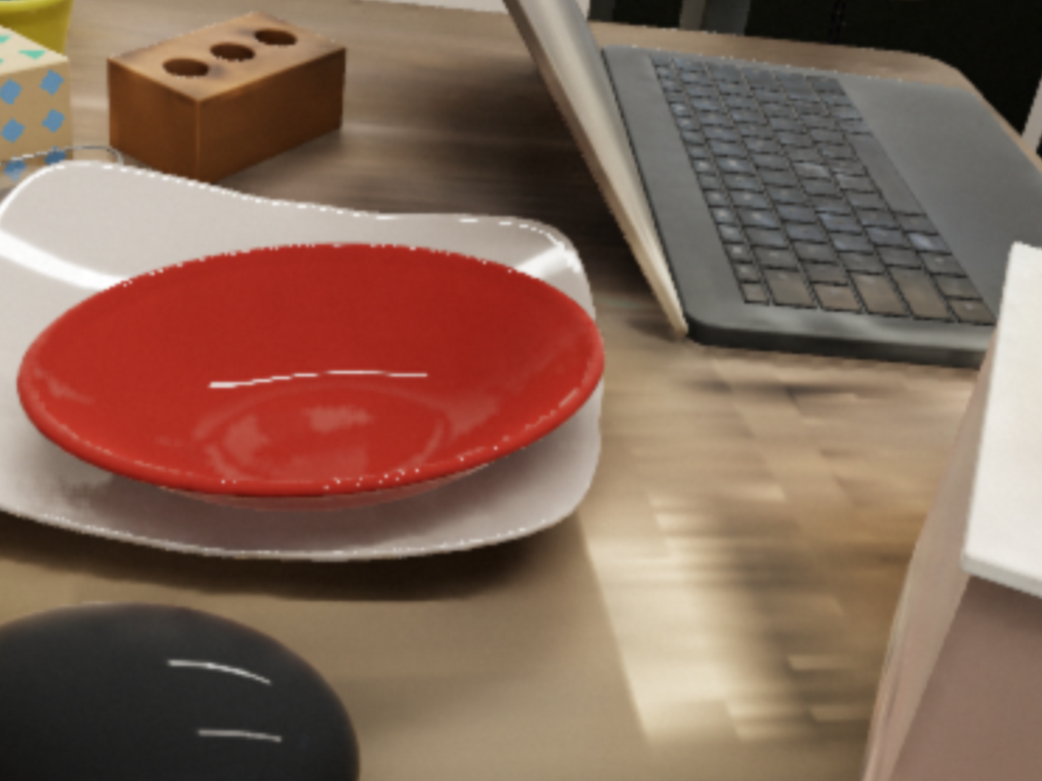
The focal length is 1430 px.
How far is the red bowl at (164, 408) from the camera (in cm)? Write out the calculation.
Actual span ≈ 16.5 cm
Opposite edges: (17, 376), (601, 376)
Apparent span = 601 - 17 = 584 px
Distance from the camera = focal length × actual span / apparent span = 1430 × 16.5 / 584 = 40.4 cm
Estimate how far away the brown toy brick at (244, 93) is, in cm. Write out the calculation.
Actual span ≈ 10.7 cm
Opposite edges: (109, 135), (345, 63)
Apparent span = √((345 - 109)² + (135 - 63)²) = 247 px
Distance from the camera = focal length × actual span / apparent span = 1430 × 10.7 / 247 = 61.9 cm
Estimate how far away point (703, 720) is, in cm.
38.2
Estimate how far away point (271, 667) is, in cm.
31.9
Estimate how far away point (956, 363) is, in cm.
56.5
